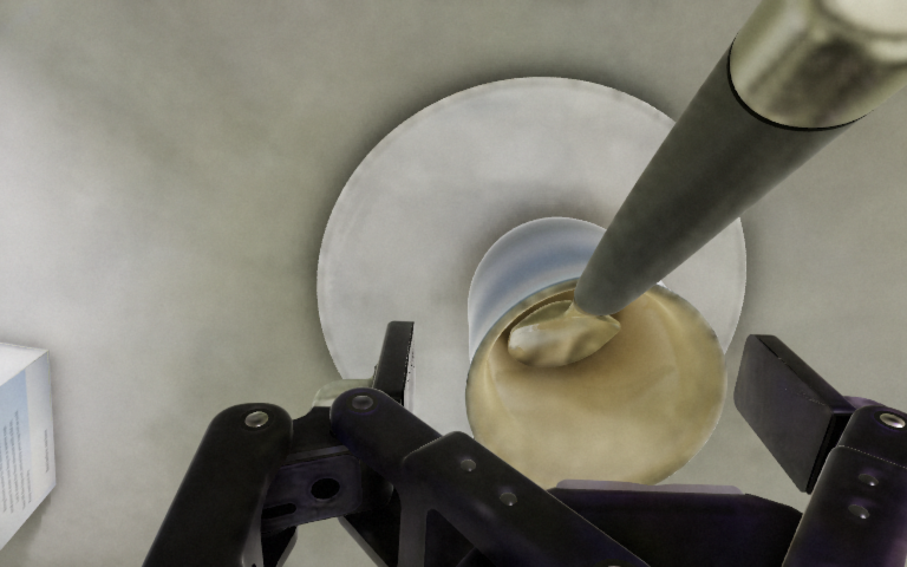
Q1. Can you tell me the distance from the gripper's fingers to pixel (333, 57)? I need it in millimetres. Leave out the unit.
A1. 111

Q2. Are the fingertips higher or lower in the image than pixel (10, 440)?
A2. higher

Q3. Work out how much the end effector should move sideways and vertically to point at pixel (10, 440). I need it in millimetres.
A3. 186 to the left, 49 down

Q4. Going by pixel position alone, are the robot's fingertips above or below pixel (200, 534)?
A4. above

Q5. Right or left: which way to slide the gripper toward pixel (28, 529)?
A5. left

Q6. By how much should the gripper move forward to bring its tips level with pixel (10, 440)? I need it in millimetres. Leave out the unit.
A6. 18

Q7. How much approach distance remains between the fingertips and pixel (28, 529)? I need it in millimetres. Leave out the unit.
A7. 41

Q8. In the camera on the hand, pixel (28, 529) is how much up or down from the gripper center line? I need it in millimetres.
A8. 112 down

